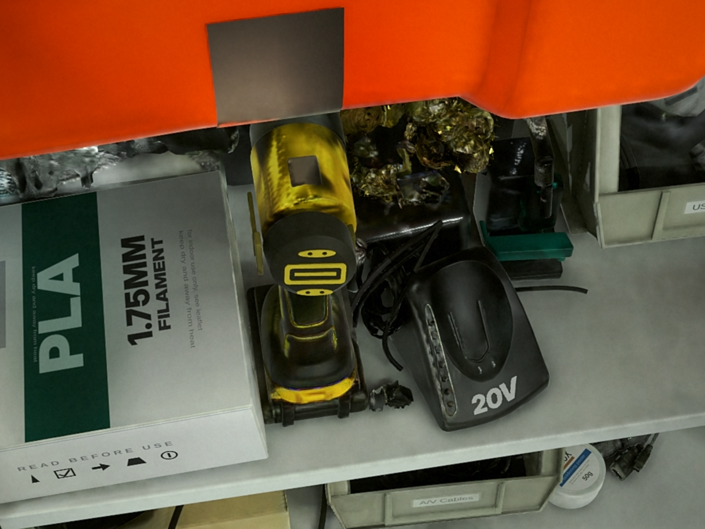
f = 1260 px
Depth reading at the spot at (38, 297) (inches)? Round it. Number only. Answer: 33
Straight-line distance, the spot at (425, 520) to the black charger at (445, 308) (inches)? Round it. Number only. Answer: 13
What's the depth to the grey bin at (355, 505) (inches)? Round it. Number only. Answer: 43
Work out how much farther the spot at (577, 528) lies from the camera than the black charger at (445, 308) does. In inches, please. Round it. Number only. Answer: 12
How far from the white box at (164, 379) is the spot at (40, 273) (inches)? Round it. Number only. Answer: 5
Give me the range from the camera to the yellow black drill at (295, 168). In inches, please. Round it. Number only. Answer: 28
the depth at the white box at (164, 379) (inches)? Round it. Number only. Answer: 31
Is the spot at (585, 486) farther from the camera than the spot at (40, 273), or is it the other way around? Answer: spot at (585, 486)
